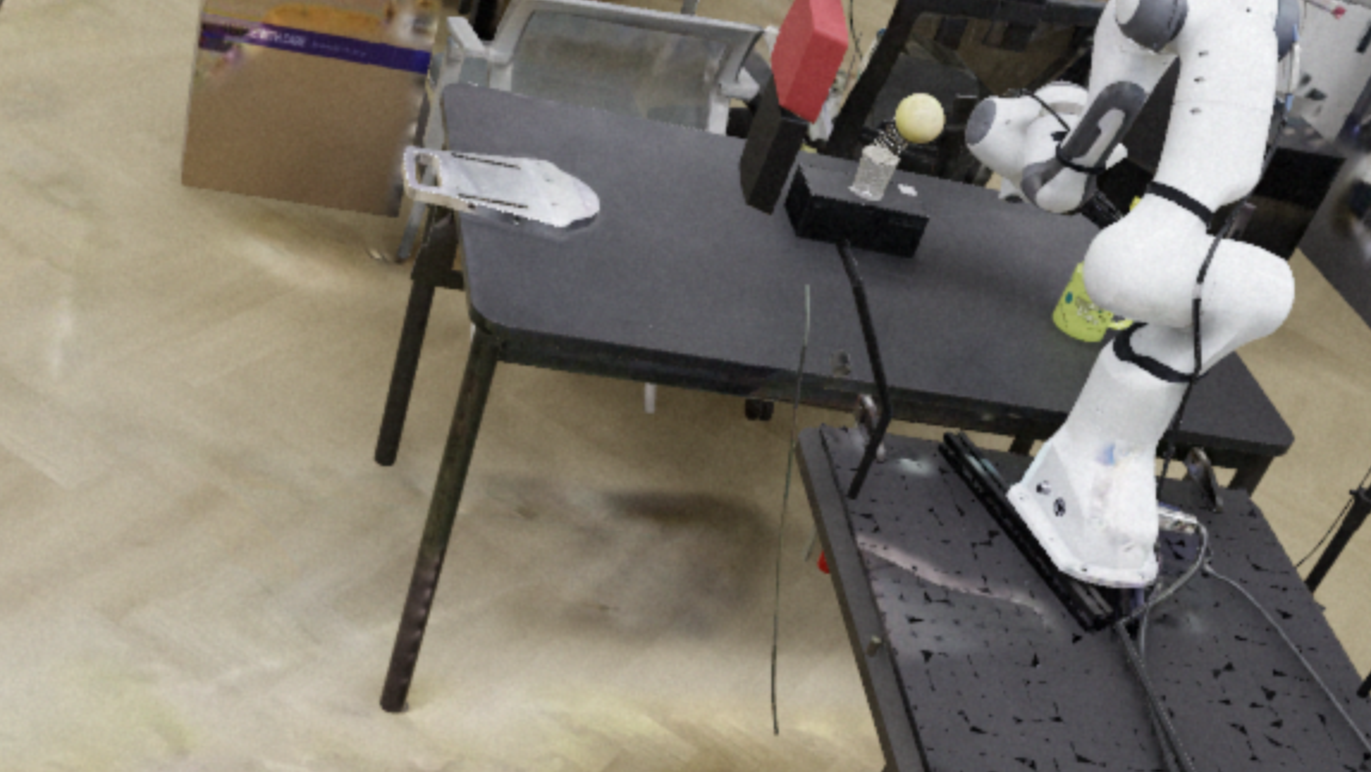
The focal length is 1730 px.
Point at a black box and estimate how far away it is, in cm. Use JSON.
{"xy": [887, 235], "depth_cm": 271.2}
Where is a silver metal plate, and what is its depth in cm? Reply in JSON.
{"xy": [464, 187], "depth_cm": 244.5}
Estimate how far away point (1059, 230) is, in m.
3.015
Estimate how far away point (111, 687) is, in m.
2.544
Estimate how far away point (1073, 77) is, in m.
4.045
